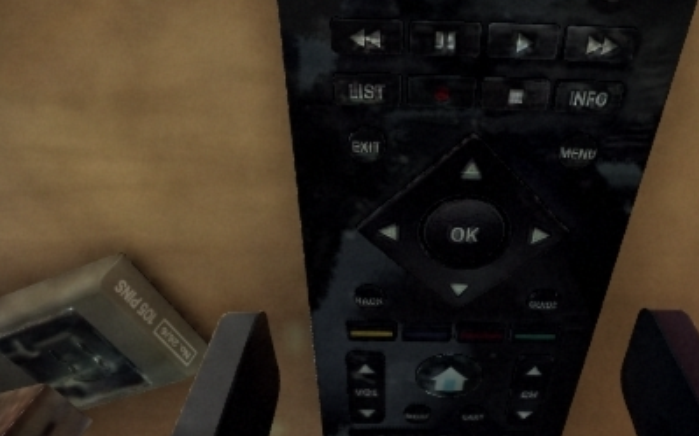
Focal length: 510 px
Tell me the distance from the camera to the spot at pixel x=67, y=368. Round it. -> 14 centimetres
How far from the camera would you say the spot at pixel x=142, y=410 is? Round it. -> 17 centimetres
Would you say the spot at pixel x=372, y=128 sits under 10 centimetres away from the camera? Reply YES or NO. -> YES
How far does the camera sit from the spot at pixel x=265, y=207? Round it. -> 12 centimetres
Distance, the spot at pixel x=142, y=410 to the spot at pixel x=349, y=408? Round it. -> 8 centimetres
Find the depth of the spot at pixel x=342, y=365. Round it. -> 11 centimetres
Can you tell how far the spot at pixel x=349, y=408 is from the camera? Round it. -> 11 centimetres
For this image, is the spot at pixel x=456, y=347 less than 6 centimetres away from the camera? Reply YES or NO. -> NO
